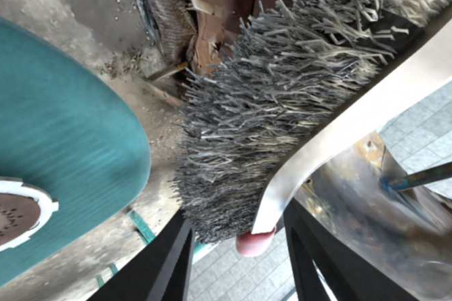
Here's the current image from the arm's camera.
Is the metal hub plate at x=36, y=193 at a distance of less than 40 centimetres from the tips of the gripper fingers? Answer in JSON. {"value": true}
